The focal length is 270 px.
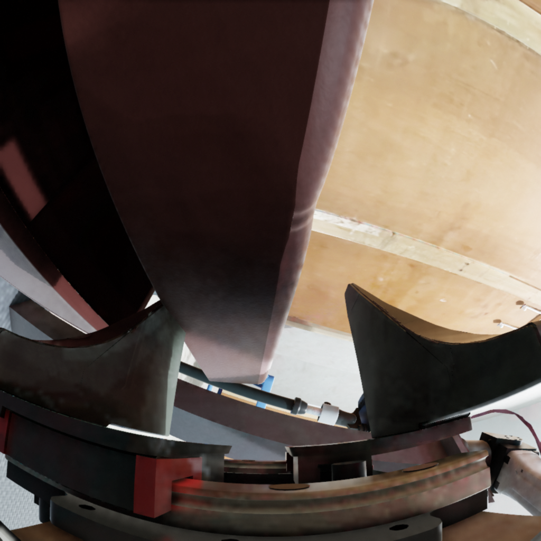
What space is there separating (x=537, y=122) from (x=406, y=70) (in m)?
0.245

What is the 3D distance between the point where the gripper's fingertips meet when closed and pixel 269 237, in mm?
67

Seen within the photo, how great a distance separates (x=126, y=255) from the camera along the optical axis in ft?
0.994

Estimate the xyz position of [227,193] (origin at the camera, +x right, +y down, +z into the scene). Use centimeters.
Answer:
(-1.0, -1.8, 6.3)

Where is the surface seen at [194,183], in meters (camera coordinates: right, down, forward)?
(-0.018, -0.020, 0.060)

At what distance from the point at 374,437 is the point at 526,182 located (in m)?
0.537

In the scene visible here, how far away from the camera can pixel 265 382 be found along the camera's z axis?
1.177 metres

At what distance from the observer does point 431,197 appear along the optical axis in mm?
444

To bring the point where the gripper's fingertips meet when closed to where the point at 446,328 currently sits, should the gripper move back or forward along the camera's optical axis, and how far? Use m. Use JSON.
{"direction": "back", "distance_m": 0.067}

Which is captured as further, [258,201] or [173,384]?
[173,384]

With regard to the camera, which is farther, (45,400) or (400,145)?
(400,145)

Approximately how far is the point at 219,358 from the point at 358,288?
0.347 ft

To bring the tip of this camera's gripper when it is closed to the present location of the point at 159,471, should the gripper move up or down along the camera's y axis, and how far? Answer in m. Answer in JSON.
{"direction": "down", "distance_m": 0.017}

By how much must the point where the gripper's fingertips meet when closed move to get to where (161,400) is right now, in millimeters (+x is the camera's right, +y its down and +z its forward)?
(-45, 51, -36)

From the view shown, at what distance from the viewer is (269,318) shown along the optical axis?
4.73 inches

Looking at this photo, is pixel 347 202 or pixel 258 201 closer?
pixel 258 201

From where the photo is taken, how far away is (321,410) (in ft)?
2.299

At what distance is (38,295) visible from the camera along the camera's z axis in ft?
0.657

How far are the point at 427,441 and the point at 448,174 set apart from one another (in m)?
0.484

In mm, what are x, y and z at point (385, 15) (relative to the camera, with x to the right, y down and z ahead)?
(158, -350, 232)

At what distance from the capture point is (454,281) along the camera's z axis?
58.6 cm

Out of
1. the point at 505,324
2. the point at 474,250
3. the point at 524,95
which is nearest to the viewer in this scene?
the point at 524,95

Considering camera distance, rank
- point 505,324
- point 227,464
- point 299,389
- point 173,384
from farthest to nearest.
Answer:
point 299,389, point 505,324, point 173,384, point 227,464

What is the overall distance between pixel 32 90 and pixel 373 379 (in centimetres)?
53.0

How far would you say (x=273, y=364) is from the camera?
5.065 feet

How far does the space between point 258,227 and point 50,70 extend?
49.0 cm

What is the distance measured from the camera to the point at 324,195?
53.0 centimetres
